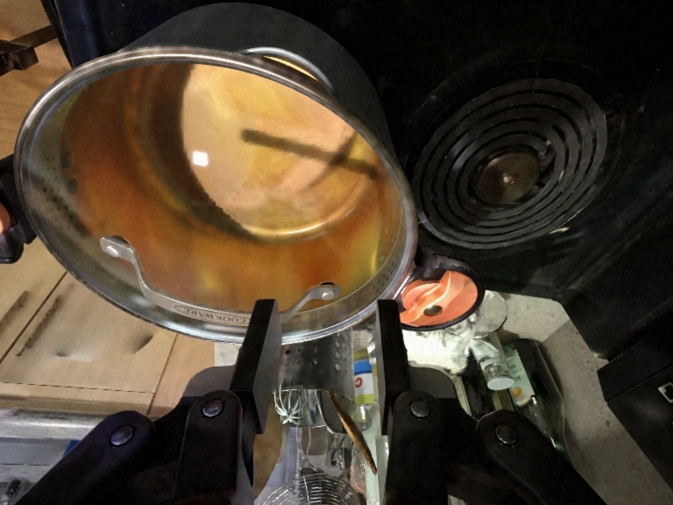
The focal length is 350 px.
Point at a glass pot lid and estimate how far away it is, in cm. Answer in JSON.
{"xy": [131, 157], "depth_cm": 16.0}
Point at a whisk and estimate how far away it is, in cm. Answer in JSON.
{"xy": [290, 418], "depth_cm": 35.4}
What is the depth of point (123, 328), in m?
1.085
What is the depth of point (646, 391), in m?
0.349
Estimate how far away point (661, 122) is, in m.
0.323
